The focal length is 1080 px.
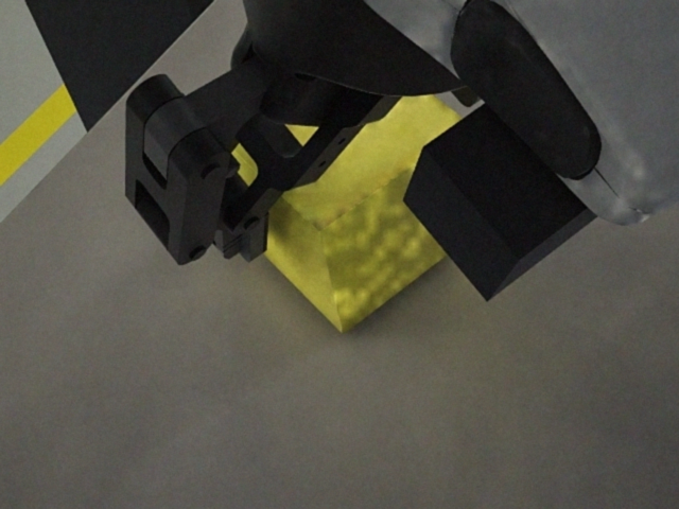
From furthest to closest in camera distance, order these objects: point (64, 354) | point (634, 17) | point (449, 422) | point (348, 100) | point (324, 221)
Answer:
point (64, 354), point (449, 422), point (324, 221), point (348, 100), point (634, 17)

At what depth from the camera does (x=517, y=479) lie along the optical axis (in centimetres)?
31.9

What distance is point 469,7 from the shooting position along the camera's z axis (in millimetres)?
163

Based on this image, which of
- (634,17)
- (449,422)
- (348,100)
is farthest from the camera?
(449,422)

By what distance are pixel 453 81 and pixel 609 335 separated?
0.464 feet

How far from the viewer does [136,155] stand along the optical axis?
0.263m

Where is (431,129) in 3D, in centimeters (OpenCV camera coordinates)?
(2.7, -3.7, 32.2)

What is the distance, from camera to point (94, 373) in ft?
1.170

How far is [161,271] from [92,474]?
0.249ft

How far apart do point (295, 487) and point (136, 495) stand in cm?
4.9

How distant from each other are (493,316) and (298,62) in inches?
5.68

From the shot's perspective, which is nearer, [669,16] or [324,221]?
[669,16]

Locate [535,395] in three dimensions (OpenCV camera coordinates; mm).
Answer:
(60, 43, 333)

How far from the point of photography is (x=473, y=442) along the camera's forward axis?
1.072 ft

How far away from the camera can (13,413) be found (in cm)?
35.2

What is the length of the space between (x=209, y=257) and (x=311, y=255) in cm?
6.3

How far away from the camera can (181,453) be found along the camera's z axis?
0.336 metres

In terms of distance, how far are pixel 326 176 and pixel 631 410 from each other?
0.116 metres

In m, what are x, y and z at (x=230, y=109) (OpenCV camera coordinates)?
(-0.025, -0.033, 0.247)

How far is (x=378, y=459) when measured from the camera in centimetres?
32.7

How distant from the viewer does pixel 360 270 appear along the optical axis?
33.4 centimetres

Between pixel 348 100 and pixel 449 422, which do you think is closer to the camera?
pixel 348 100

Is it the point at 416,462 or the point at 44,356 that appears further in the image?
the point at 44,356
